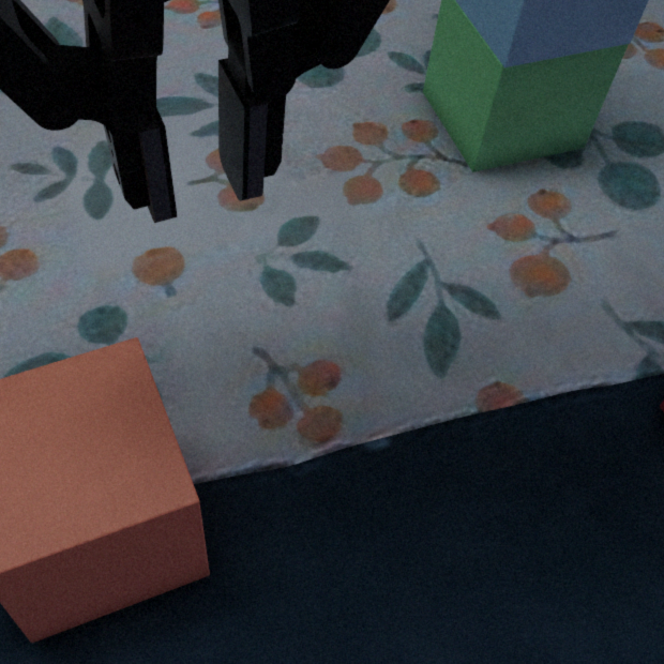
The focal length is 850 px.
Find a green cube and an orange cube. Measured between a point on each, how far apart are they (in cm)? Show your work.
Green cube: at (502, 114), depth ~ 43.3 cm
Orange cube: at (77, 542), depth ~ 26.4 cm
Offset in the image plane ~ 24.9 cm
Depth offset = 43.3 - 26.4 = 16.9 cm
Straight-line distance = sqrt(offset in the image plane**2 + depth offset**2) = sqrt(24.9**2 + 16.9**2) = 30.1 cm
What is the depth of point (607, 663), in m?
0.315
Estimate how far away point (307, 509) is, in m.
0.348
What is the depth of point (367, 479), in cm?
35.6
